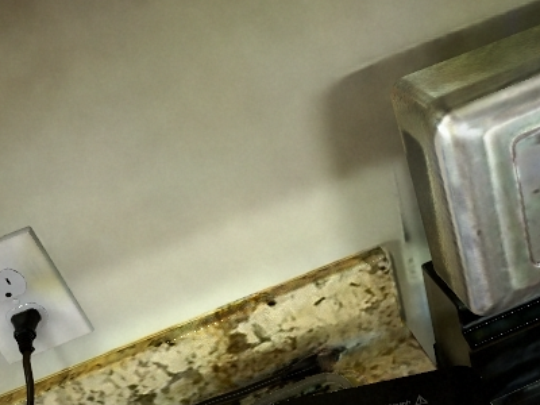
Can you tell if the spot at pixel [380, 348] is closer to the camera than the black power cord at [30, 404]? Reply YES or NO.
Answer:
NO.
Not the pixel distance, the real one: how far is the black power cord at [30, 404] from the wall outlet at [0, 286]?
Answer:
4.0 in.
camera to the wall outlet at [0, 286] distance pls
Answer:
19.9 in.
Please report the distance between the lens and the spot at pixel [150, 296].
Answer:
21.8 in.
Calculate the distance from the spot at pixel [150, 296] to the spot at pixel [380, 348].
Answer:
9.5 in.
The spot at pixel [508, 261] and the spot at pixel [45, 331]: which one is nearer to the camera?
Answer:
The spot at pixel [508, 261].
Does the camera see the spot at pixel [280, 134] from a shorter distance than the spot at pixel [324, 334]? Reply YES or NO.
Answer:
YES.
